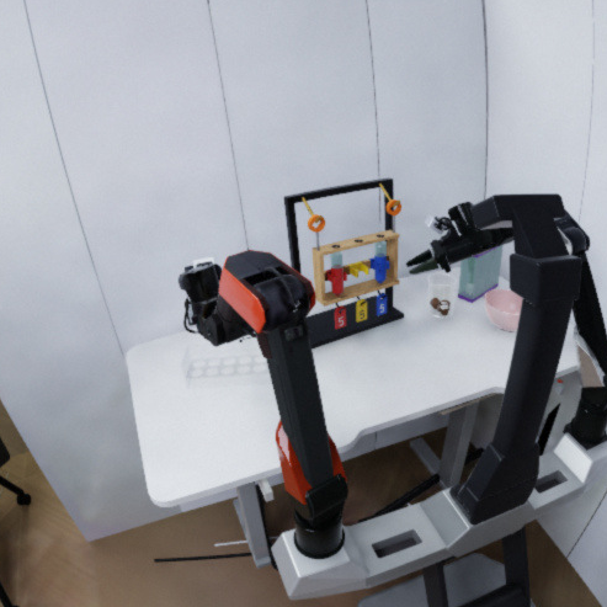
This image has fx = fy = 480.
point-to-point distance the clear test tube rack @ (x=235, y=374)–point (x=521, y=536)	73 cm
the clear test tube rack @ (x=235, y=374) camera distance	104 cm
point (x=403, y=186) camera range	137 cm
